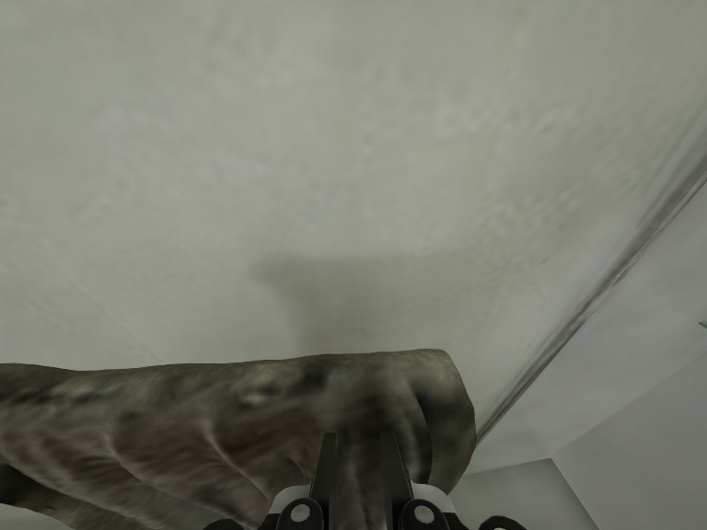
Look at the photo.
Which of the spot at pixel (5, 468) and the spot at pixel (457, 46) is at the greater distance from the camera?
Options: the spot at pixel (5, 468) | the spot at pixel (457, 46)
the spot at pixel (457, 46)
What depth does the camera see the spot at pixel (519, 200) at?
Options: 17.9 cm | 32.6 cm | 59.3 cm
32.6 cm
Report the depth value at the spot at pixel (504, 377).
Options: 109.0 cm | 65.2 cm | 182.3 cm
65.2 cm
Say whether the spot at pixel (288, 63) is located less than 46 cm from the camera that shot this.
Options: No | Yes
Yes
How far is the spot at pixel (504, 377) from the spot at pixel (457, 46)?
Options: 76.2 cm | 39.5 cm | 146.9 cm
76.2 cm
